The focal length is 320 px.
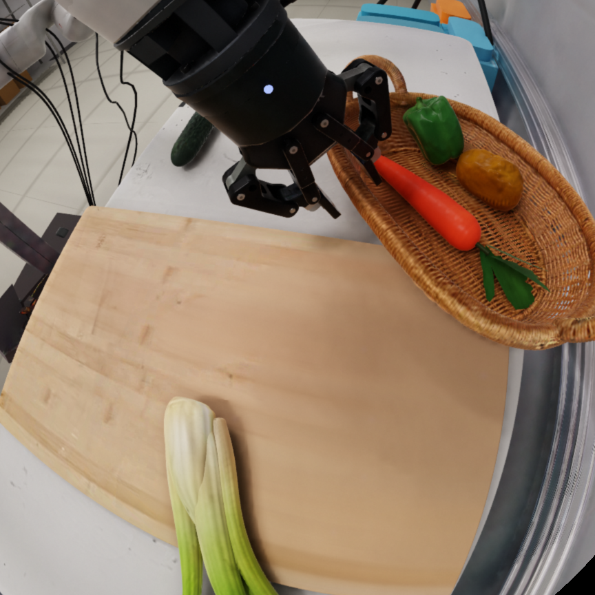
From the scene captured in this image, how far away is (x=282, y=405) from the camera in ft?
0.912

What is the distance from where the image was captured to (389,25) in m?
0.585

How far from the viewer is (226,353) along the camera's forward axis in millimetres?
299

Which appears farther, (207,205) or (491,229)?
(207,205)

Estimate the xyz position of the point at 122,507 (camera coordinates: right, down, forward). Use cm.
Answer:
(-16.3, 22.3, 24.0)

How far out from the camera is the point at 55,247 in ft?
3.151

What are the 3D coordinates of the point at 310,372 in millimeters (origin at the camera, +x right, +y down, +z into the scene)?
(13, 69, 288)

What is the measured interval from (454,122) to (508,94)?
0.746 metres

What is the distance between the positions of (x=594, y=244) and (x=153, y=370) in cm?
47.6

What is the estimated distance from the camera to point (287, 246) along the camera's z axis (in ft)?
1.110

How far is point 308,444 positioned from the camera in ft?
0.864

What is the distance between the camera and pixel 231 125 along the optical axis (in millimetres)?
144

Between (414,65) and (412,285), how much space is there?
500 millimetres

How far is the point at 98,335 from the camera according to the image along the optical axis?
1.026 ft

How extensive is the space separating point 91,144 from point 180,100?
56.8 centimetres

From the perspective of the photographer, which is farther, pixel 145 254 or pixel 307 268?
pixel 145 254

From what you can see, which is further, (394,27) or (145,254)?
(394,27)

